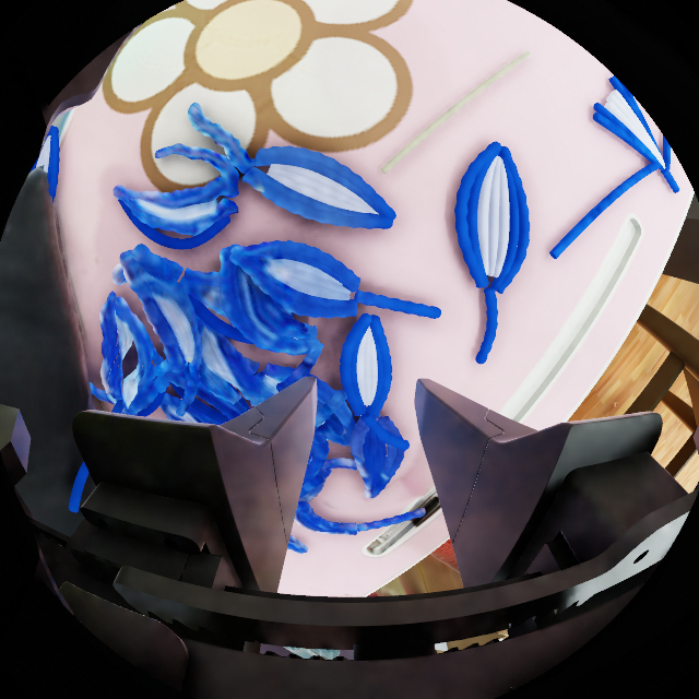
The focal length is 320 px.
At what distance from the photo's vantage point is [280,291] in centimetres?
13.1

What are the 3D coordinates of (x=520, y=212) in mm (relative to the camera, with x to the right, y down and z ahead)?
(81, -65, 128)

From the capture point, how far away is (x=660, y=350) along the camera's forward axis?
454 mm

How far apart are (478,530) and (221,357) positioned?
0.13 metres

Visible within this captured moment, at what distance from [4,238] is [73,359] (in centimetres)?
8.3

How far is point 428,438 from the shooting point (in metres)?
0.10

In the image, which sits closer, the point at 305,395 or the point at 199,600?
the point at 199,600

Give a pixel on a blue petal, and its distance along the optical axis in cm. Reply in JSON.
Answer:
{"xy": [370, 383], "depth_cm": 15.1}

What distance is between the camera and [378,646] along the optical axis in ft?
0.09

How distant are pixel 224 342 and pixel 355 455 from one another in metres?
0.09

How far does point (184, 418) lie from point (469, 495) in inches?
6.37

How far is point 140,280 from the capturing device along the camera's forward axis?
0.11 metres

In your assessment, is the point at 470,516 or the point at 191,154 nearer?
the point at 470,516

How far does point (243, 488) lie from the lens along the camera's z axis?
0.05 metres

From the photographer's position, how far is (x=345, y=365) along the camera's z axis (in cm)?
14.4

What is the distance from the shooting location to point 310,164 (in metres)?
0.12

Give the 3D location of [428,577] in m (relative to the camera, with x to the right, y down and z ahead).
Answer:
(0.141, 0.406, 0.465)

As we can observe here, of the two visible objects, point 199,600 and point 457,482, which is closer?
point 199,600
